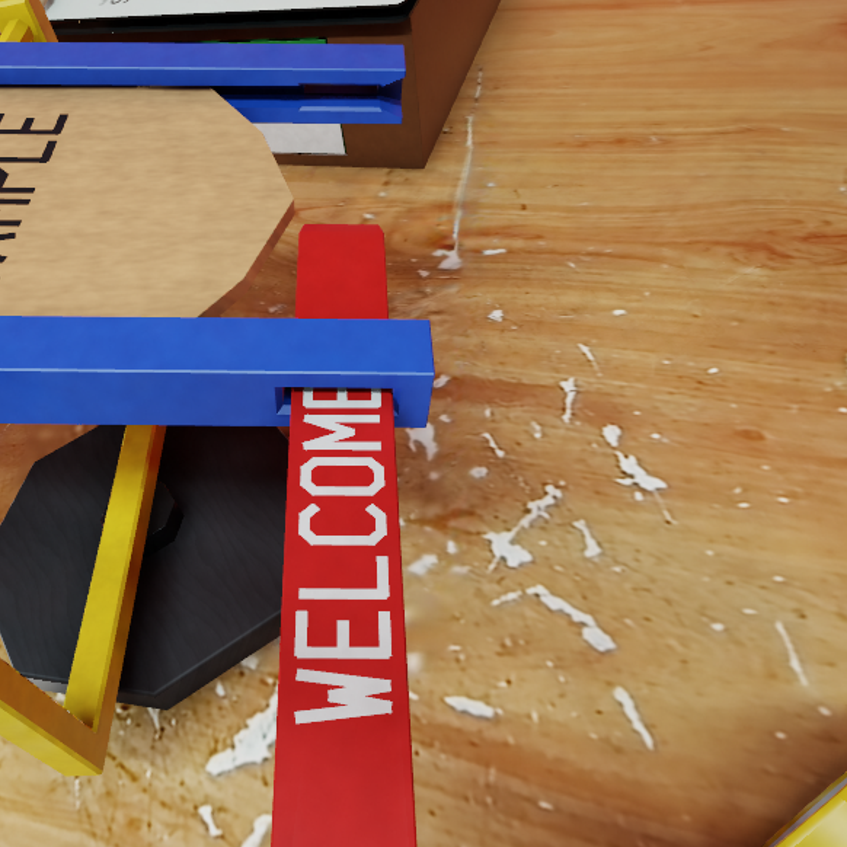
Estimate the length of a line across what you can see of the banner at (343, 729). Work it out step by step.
Physical span ≈ 1.8 cm
Edges: (276, 729), (410, 729)
Span in the image = 410 − 276 = 134 px
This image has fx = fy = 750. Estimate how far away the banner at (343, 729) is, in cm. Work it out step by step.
Distance = focal length × physical span / span in the image = 750 × 1.8 / 134 = 10.1 cm
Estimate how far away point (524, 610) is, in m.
0.25
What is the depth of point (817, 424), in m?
0.27
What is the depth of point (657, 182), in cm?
35.5
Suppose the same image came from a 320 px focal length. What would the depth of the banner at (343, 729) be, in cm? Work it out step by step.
Distance = focal length × physical span / span in the image = 320 × 1.8 / 134 = 4.3 cm
